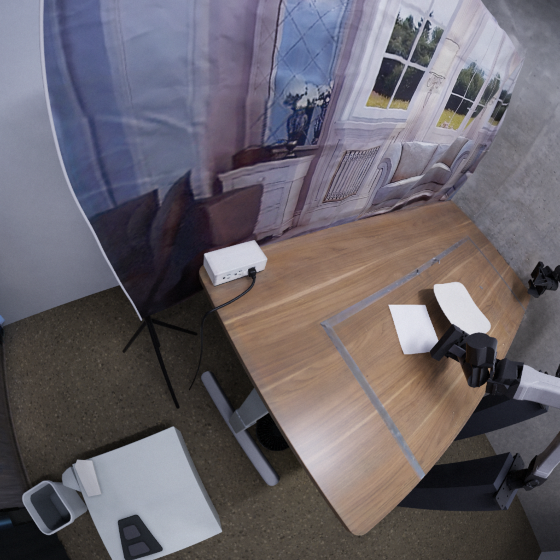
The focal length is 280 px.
**Quick one: depth of pixel x=406, y=400 (cm)?**
58.4 centimeters

**Let me know how far beyond pixel x=197, y=65 the waste bin near x=69, y=501 sits along the viewing direction. (Unit: cm)**
35.1 centimeters

**What's the camera depth reading for the white rounded rectangular panel near x=457, y=303 (cm)?**
75.9 centimeters

